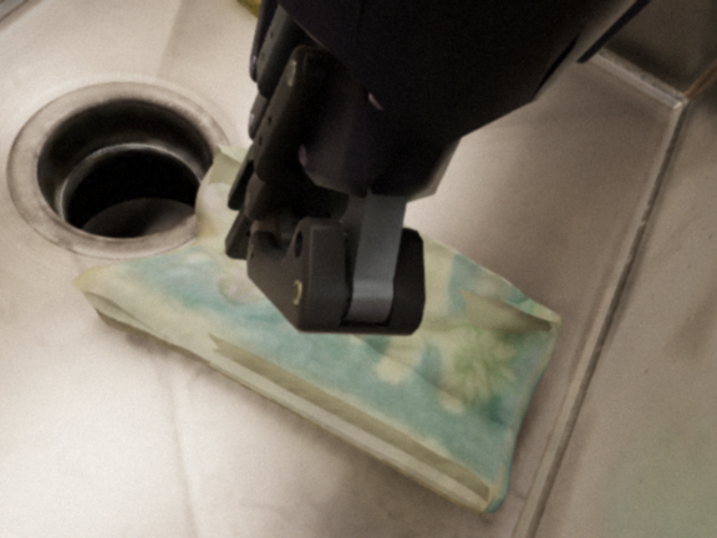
The distance from the camera to the spot at pixel 306,365 is 28 cm.
Comparing how far the spot at pixel 606,229 and the spot at pixel 308,527 are from the camera, the nearer is the spot at pixel 308,527.
The distance between the lens and the spot at pixel 294,203 is 18 cm.
The spot at pixel 306,365 and the spot at pixel 294,203 sit about 12 cm from each other.
